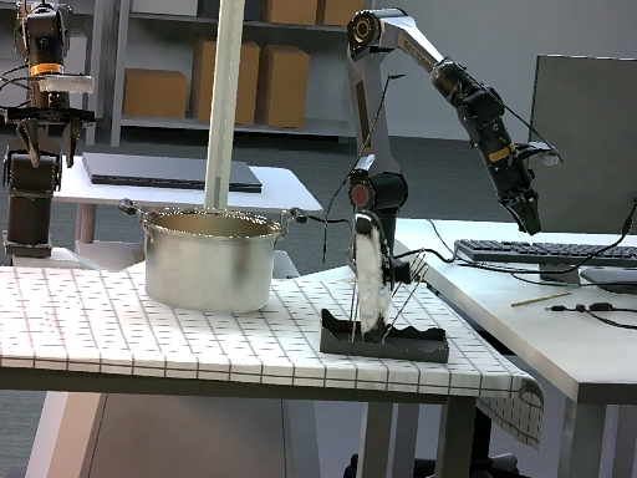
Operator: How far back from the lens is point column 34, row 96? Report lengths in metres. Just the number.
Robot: 3.93
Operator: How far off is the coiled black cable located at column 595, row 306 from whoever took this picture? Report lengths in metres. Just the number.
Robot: 4.17
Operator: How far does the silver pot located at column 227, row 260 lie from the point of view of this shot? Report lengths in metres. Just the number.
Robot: 3.89
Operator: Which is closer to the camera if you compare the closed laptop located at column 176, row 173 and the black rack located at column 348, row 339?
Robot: black rack
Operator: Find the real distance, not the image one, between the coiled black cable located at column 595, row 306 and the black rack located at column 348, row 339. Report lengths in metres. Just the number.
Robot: 0.56
